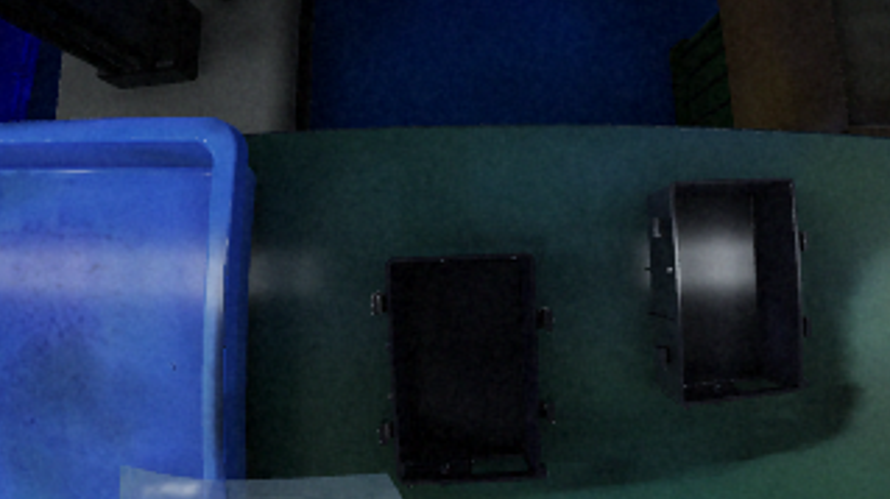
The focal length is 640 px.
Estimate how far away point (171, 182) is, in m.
0.381
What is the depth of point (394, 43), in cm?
115.2
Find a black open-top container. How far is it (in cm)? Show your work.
Pixel: (475, 305)
Edges: (459, 254), (468, 482)
Size in the image = √((468 - 459)² + (482 - 254)²) = 228 px
Actual size ≈ 12.6 cm
Depth = focal length × actual size / size in the image = 640 × 12.6 / 228 = 35.4 cm
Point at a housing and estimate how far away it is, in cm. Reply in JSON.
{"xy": [701, 266], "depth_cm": 38.4}
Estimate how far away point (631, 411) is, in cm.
38.5
